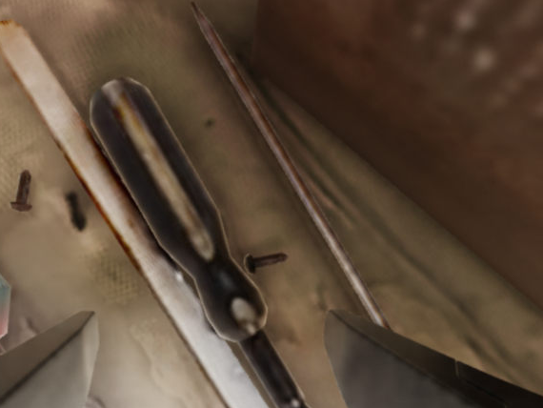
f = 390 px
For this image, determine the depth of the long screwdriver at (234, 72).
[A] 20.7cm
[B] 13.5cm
[B] 13.5cm

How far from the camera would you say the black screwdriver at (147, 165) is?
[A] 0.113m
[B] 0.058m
[A] 0.113m

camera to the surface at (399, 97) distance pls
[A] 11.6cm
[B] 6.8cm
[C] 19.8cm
[A] 11.6cm

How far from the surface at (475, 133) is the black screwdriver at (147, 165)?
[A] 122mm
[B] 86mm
[B] 86mm

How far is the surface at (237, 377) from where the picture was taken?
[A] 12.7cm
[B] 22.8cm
[A] 12.7cm

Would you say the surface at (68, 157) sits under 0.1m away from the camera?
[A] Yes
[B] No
[B] No

